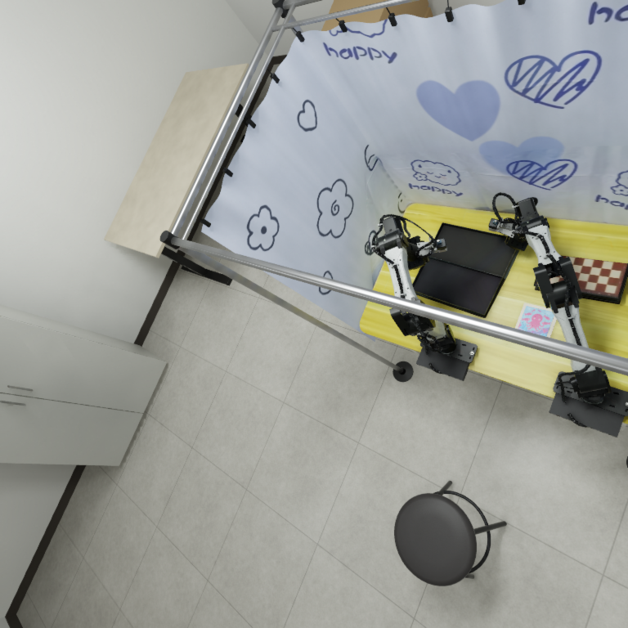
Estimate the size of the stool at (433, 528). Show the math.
True size ≈ 43.1 cm
Edges: (402, 506), (481, 564)
Apparent size = √((481 - 402)² + (564 - 506)²) = 98 px
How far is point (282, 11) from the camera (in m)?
1.141
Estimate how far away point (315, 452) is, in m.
2.537
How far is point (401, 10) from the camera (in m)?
2.464
